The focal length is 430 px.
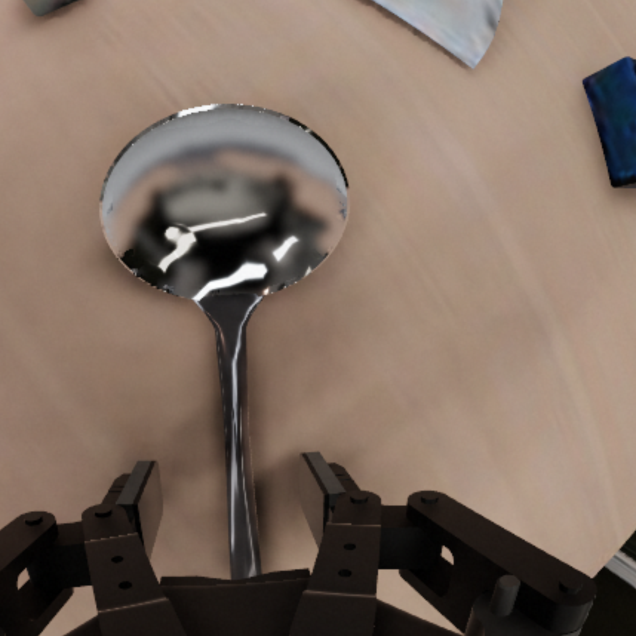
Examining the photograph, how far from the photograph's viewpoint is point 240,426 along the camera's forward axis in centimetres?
14.3

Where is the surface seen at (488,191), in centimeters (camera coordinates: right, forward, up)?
(7.5, 17.0, 5.4)

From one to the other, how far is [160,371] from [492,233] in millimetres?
145

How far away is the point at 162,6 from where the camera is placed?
0.443 feet

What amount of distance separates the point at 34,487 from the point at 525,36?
0.315 meters

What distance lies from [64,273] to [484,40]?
0.207 m

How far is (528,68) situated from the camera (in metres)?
0.174

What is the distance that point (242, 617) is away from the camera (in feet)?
0.200

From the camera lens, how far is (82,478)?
0.456ft

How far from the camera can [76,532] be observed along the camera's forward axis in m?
0.087

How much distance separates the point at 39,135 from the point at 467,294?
0.182 metres

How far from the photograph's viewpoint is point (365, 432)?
163mm

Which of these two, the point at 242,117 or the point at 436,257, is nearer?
the point at 242,117

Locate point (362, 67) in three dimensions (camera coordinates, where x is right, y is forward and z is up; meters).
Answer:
(0.022, 0.155, 0.102)

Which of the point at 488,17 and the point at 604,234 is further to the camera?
the point at 604,234

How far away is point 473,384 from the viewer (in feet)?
0.566

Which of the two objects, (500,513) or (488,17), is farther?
(500,513)
